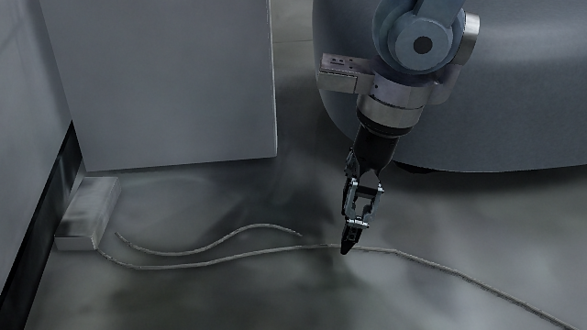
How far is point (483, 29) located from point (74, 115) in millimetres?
601

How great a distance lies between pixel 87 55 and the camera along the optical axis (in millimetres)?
850

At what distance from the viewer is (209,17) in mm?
837

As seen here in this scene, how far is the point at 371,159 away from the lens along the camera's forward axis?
698 mm

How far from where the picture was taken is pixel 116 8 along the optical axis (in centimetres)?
81.6

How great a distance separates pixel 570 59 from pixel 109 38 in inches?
24.29

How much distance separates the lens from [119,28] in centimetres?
83.3

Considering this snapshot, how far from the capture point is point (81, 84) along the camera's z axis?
0.874 meters

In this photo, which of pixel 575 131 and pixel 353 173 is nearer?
pixel 353 173

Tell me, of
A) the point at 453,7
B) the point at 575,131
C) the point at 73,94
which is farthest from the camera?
the point at 73,94

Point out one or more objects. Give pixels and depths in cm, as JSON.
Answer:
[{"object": "grey cable", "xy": [150, 267], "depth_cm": 78.8}]

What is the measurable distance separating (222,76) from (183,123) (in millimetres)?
101

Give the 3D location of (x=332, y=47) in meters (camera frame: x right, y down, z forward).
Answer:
(0.058, -0.176, 0.887)

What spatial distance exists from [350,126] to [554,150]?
0.288m

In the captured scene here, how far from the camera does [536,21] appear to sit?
2.549 feet

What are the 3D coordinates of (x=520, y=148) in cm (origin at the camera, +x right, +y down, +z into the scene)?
(31.0, -2.3, 81.3)

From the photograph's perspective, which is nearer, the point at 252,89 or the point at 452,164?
the point at 452,164

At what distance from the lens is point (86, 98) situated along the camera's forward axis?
2.912 ft
